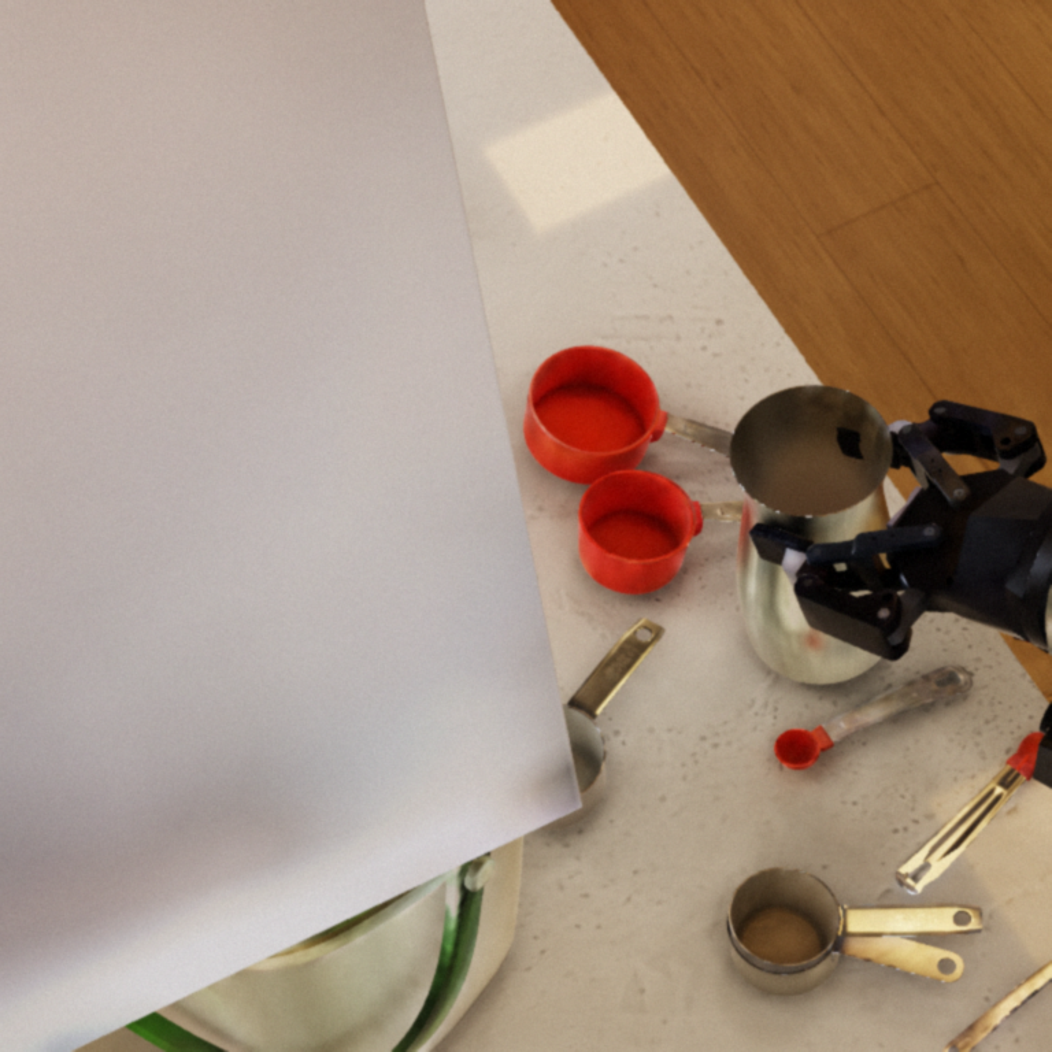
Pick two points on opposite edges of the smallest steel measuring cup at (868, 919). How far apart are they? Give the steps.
Actual size ≈ 12.5 cm
Opposite edges: (728, 919), (982, 919)
Apparent size = 982 − 728 = 254 px
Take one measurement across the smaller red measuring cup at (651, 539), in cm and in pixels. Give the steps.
Actual size ≈ 6.6 cm
Opposite edges: (633, 594), (671, 479)
Apparent size = √((671 − 633)² + (594 − 479)²) = 121 px
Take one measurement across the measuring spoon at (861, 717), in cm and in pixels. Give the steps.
Actual size ≈ 11.2 cm
Opposite edges: (778, 758), (965, 668)
Apparent size = √((965 − 778)² + (758 − 668)²) = 208 px
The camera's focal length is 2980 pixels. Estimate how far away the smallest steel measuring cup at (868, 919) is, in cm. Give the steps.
Distance from the camera = focal length × actual size ÷ apparent size = 2980 × 12.5 ÷ 254 = 146.7 cm
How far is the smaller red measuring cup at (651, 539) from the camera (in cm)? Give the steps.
Distance from the camera = focal length × actual size ÷ apparent size = 2980 × 6.6 ÷ 121 = 162.5 cm
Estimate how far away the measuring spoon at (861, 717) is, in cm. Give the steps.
Distance from the camera = focal length × actual size ÷ apparent size = 2980 × 11.2 ÷ 208 = 160.5 cm
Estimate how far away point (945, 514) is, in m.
1.433
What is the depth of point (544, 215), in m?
1.782
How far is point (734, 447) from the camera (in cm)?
147.4
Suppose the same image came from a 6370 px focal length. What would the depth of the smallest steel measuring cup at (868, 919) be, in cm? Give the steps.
Distance from the camera = focal length × actual size ÷ apparent size = 6370 × 12.5 ÷ 254 = 313.5 cm
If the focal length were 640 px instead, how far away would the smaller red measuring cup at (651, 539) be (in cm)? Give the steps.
Distance from the camera = focal length × actual size ÷ apparent size = 640 × 6.6 ÷ 121 = 34.9 cm
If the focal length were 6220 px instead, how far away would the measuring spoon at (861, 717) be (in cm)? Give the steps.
Distance from the camera = focal length × actual size ÷ apparent size = 6220 × 11.2 ÷ 208 = 334.9 cm
